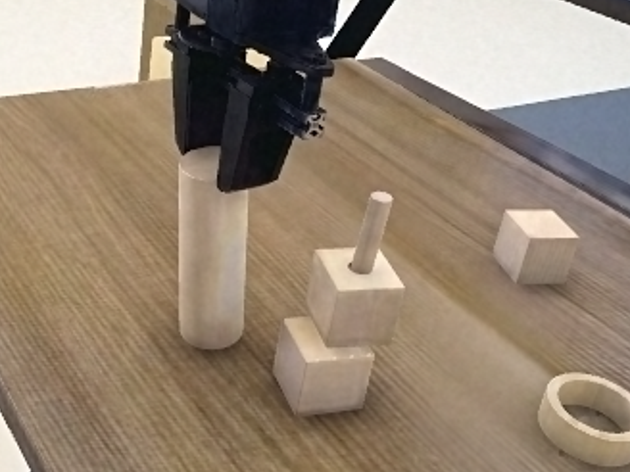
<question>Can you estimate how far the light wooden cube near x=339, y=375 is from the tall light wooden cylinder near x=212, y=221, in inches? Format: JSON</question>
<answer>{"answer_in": 3.2}</answer>
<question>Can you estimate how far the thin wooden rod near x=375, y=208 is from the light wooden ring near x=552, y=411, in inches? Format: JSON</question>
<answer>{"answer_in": 4.7}</answer>
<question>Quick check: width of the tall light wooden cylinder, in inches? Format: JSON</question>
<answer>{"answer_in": 1.1}</answer>
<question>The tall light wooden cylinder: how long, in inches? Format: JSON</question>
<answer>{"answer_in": 3.7}</answer>
